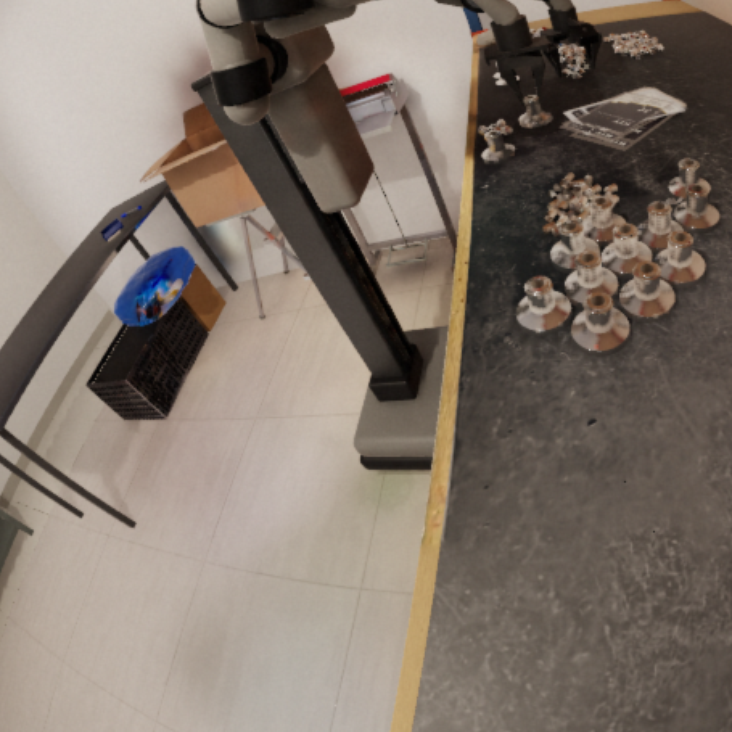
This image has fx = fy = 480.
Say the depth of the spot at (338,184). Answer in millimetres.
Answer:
876 millimetres
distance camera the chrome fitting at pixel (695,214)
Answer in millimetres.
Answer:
417 millimetres
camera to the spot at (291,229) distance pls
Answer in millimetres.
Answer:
1036 millimetres
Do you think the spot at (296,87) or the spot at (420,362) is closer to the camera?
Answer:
the spot at (296,87)
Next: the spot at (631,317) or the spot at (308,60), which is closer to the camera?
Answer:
the spot at (631,317)
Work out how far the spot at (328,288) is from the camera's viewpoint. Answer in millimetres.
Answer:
1163 millimetres
